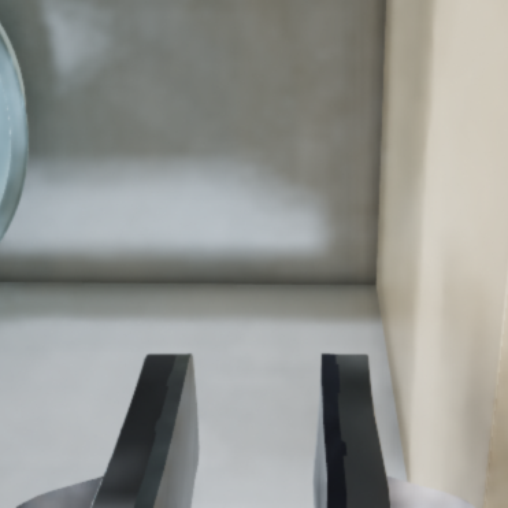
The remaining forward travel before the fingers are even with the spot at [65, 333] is 20.2 centimetres.
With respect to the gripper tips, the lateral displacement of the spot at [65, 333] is 11.1 centimetres to the left.
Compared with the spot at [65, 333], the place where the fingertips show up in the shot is lower.
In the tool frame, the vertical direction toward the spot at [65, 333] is down.
